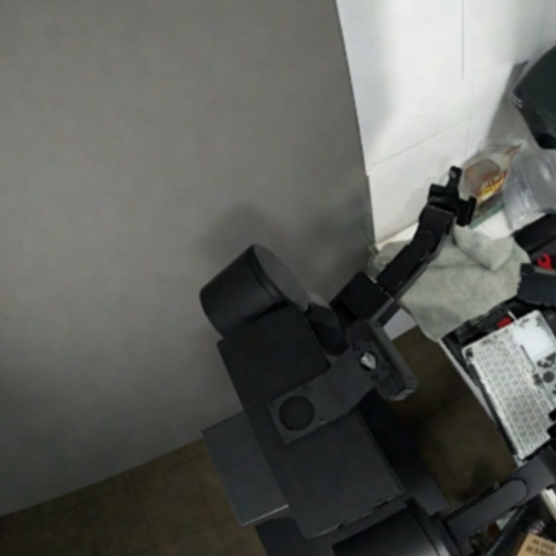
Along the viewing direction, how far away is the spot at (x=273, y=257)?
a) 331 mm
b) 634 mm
b
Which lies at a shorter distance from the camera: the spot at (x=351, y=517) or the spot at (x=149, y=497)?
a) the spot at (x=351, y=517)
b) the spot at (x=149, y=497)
a
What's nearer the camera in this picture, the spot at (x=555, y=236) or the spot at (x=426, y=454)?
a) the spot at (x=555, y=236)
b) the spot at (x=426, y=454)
a
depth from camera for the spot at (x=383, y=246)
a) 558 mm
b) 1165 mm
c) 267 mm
b
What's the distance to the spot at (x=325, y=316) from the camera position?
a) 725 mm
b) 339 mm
a
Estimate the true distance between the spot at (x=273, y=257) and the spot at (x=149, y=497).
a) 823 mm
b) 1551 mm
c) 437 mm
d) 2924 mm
b
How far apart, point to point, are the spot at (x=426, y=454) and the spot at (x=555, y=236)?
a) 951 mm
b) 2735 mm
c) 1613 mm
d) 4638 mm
a
